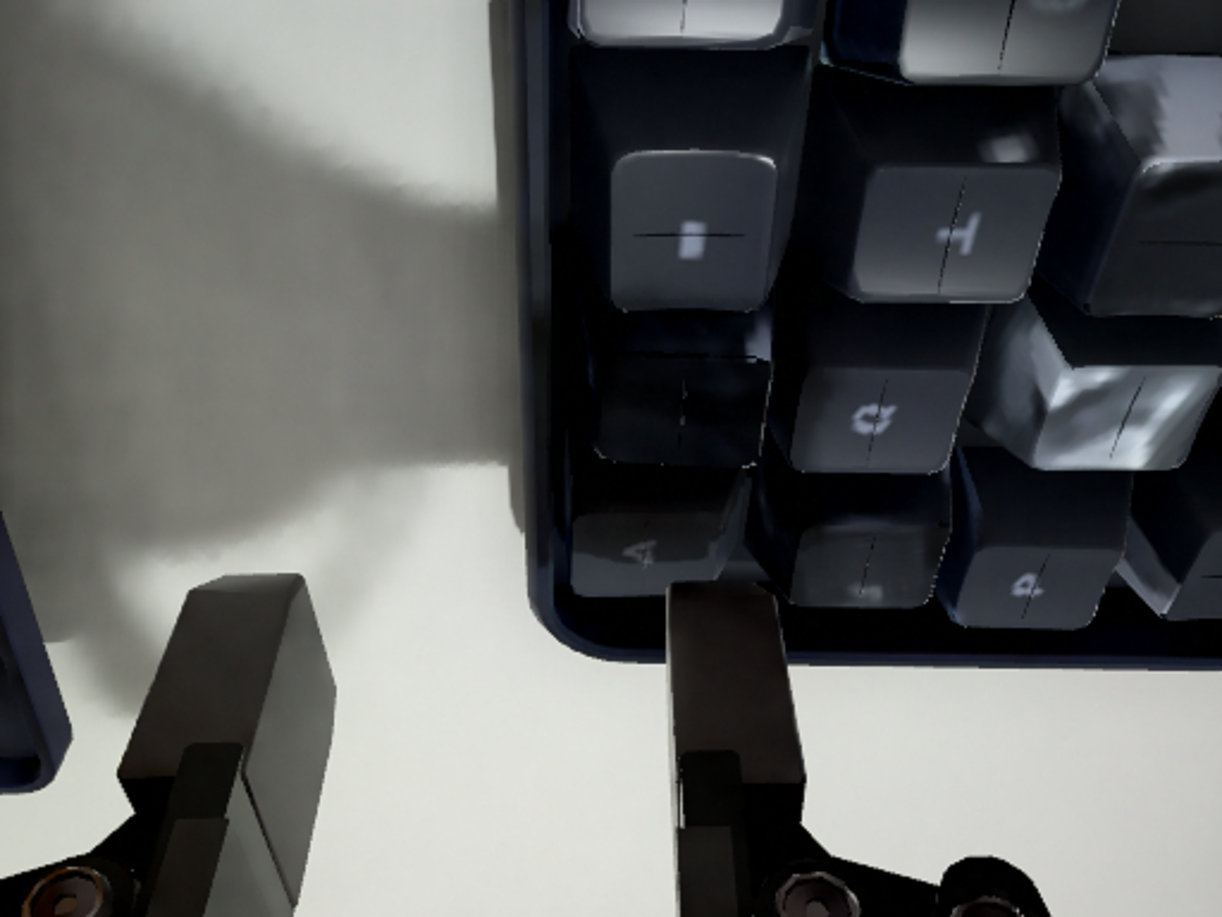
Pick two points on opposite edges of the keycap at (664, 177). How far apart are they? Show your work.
Physical span ≈ 1.7 cm
Edges: (571, 177), (796, 177)
Span in the image = 796 - 571 = 225 px
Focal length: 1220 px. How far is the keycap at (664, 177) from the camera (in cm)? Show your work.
Distance from the camera = focal length × physical span / span in the image = 1220 × 1.7 / 225 = 9.2 cm
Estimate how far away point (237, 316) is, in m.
0.110
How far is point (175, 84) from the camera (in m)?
0.094
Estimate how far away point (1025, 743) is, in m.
0.159
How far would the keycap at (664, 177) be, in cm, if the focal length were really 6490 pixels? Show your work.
Distance from the camera = focal length × physical span / span in the image = 6490 × 1.7 / 225 = 49.0 cm
